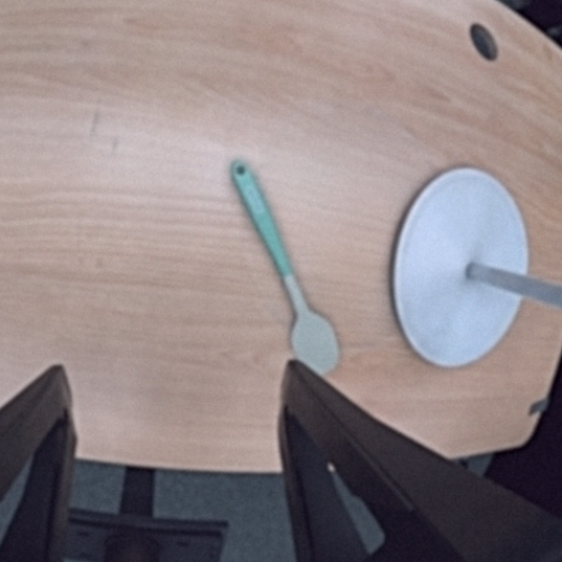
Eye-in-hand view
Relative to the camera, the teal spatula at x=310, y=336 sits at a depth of 337 mm.
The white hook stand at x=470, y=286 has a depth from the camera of 375 mm.
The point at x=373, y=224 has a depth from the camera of 342 mm.
